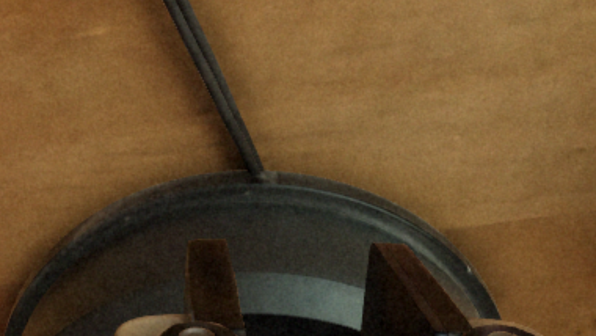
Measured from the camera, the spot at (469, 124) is 281 millimetres away.
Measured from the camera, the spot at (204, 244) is 163 millimetres away.
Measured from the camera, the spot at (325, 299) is 243 millimetres away.
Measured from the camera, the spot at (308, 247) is 257 millimetres away.
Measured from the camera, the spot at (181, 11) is 251 millimetres away.
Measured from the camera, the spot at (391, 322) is 158 millimetres away.
